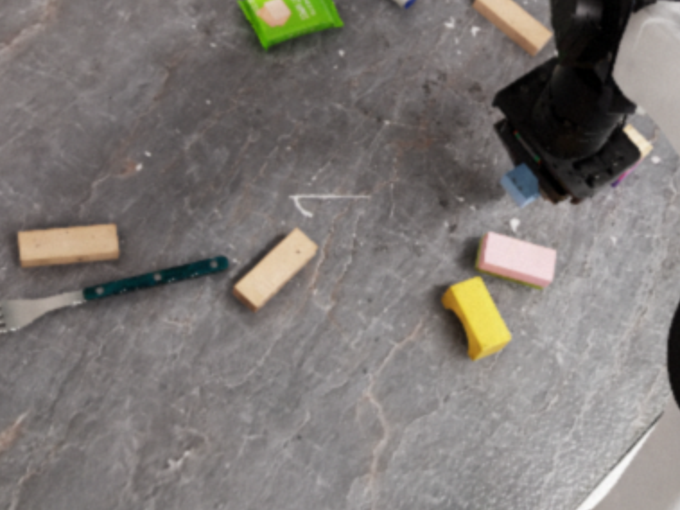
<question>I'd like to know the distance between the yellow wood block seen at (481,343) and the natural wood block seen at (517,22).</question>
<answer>13.1 inches.</answer>
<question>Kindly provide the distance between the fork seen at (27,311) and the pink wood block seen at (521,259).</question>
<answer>15.6 inches.</answer>
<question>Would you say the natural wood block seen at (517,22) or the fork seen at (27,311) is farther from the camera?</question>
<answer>The natural wood block.</answer>
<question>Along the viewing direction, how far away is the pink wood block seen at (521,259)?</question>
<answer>37.9 inches.</answer>
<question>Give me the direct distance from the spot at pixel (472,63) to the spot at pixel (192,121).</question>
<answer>10.6 inches.</answer>
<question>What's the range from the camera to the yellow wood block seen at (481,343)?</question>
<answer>36.4 inches.</answer>
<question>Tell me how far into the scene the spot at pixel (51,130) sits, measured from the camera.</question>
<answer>37.7 inches.</answer>
